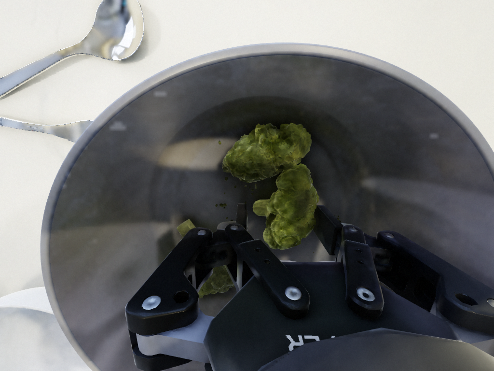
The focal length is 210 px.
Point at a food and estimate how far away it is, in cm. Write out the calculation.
Position in the image: (292, 222)
Opposite edges: (276, 178), (300, 242)
Apparent size = √((300 - 276)² + (242 - 178)²) = 68 px
Actual size ≈ 5.3 cm
Depth = focal length × actual size / apparent size = 210 × 5.3 / 68 = 16.4 cm
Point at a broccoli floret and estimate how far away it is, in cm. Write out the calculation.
Position in the image: (289, 141)
Opposite edges: (222, 169), (306, 131)
Apparent size = √((306 - 222)² + (169 - 131)²) = 92 px
Actual size ≈ 6.6 cm
Depth = focal length × actual size / apparent size = 210 × 6.6 / 92 = 15.1 cm
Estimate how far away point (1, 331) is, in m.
0.231
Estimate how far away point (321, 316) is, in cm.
7.1
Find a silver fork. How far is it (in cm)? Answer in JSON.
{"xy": [72, 132], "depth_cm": 18.7}
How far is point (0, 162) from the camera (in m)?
0.200
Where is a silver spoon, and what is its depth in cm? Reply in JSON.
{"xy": [127, 21], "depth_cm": 15.8}
